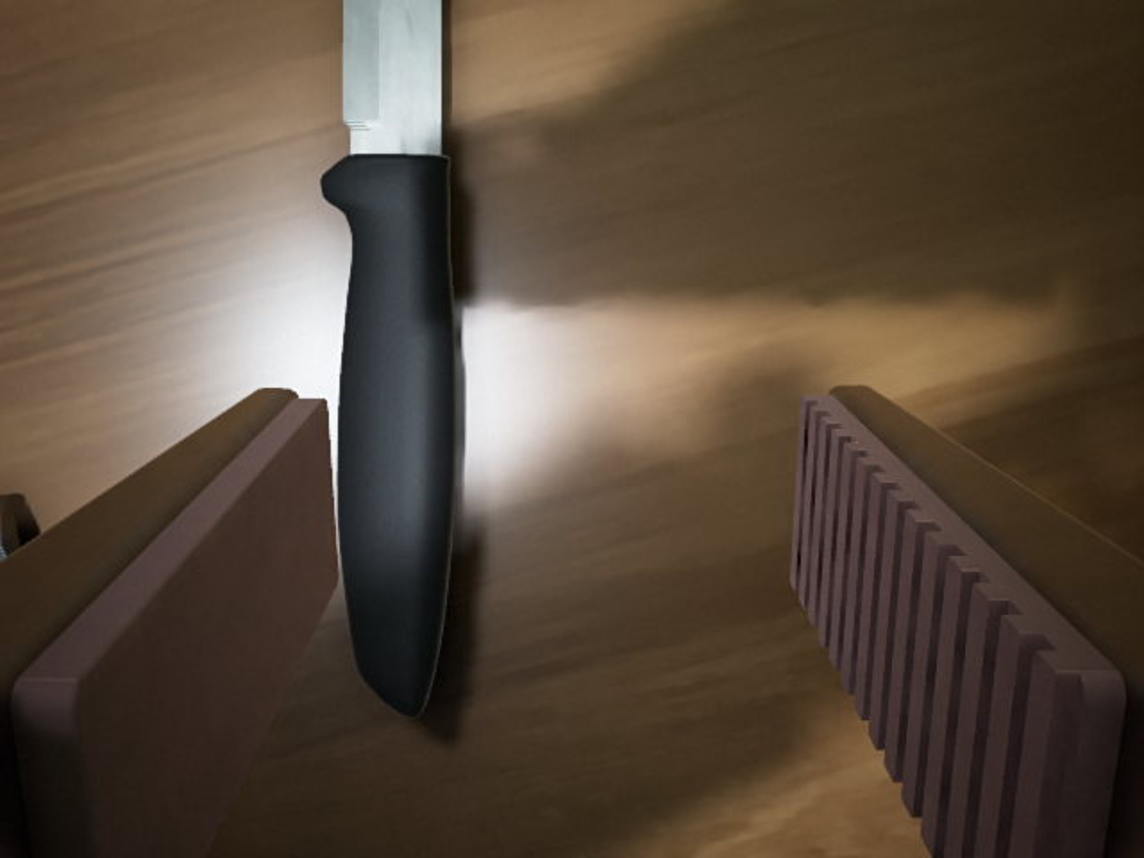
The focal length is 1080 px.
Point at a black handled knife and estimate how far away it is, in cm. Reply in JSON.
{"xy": [381, 435], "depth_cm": 21.0}
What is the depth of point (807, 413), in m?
0.101
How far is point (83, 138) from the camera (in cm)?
21.0
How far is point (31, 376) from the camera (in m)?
0.218
